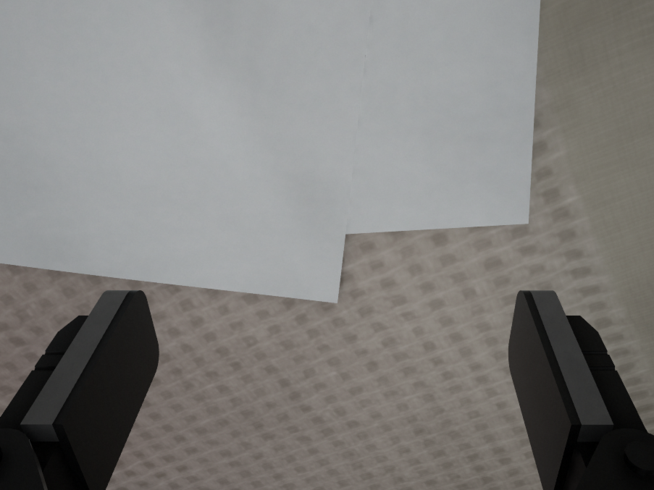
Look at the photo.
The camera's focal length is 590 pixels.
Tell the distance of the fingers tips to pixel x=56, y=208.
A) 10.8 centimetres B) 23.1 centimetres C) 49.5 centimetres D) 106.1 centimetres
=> A
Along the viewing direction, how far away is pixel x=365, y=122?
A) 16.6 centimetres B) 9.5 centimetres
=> A
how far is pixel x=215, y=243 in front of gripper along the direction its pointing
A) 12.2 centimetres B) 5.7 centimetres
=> B
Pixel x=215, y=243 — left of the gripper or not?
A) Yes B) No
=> A
